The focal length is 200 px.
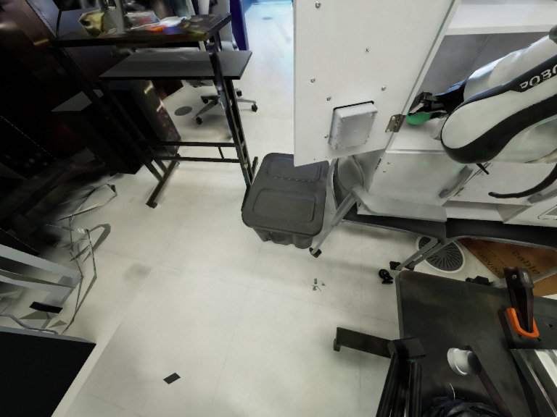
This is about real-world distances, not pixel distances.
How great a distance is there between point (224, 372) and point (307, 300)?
1.654 ft

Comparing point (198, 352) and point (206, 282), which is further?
point (206, 282)

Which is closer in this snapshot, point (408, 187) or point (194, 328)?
point (408, 187)

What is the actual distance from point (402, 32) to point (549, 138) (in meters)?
0.258

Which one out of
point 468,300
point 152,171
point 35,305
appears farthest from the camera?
point 152,171

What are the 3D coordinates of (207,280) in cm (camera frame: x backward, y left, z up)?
(-115.0, 41.1, -42.0)

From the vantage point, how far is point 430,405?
0.273 meters

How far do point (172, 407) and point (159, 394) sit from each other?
0.287 ft

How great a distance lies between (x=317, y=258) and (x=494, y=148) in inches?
39.09

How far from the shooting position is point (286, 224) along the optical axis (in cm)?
100.8

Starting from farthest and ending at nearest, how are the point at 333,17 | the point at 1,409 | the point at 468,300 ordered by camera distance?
the point at 1,409
the point at 468,300
the point at 333,17

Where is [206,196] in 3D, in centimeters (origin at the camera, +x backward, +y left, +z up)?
(-152.0, 55.5, 9.2)

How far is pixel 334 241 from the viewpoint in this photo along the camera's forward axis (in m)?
1.237

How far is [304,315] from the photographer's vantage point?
3.329 ft

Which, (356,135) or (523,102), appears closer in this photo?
(523,102)

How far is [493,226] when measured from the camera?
0.742 meters

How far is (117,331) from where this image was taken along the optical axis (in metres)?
1.030

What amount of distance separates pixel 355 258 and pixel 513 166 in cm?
78.7

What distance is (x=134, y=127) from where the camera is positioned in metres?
1.236

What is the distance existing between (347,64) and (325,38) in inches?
2.41

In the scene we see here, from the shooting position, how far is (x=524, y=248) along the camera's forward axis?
91.2 centimetres

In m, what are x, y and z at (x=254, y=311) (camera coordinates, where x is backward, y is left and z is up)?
(-1.039, 0.124, -0.543)

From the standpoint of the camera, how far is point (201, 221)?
1392 millimetres
